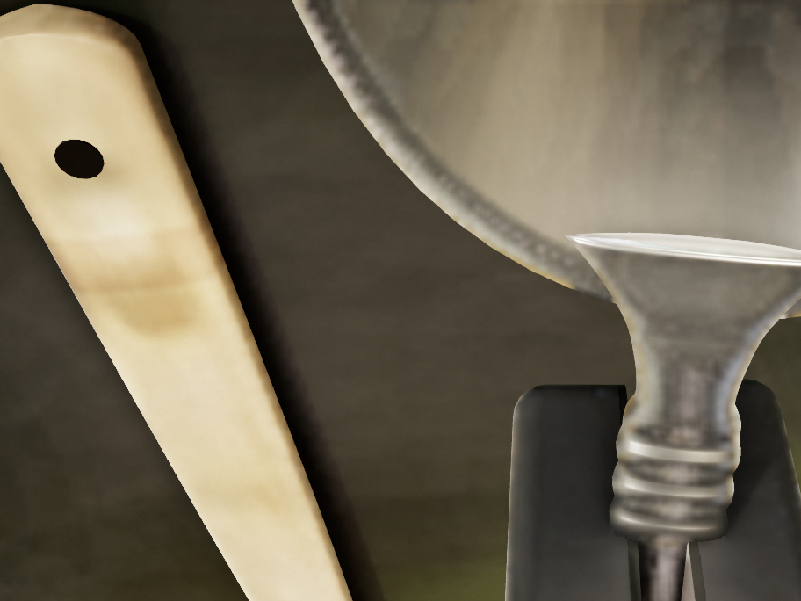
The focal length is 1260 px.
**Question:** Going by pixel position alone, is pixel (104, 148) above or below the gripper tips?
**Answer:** above

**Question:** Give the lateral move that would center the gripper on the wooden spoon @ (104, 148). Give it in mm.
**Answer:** left by 61

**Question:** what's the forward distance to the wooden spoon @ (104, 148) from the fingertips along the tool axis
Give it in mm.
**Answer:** 80

